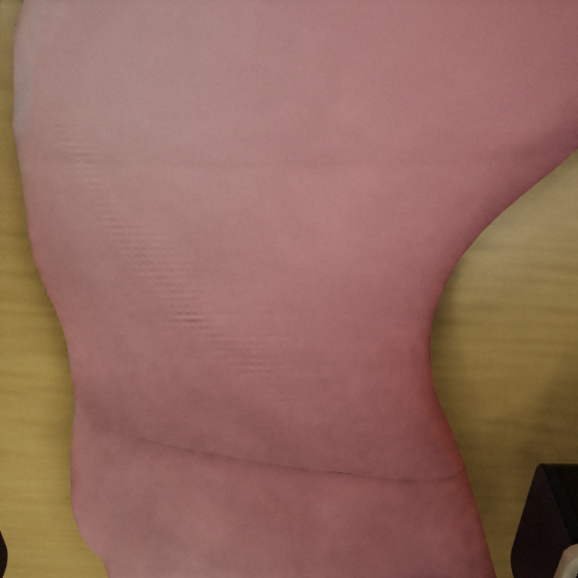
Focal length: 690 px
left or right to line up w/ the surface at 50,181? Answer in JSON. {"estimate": "left"}
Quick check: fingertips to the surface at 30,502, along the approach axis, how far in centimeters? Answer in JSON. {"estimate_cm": 2.5}
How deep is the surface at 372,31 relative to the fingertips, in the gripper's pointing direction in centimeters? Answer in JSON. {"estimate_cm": 0.6}
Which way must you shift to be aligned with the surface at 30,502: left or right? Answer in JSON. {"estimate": "left"}
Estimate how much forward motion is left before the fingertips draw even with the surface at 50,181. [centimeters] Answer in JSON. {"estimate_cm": 0.6}
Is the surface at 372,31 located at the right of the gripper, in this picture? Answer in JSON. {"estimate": true}
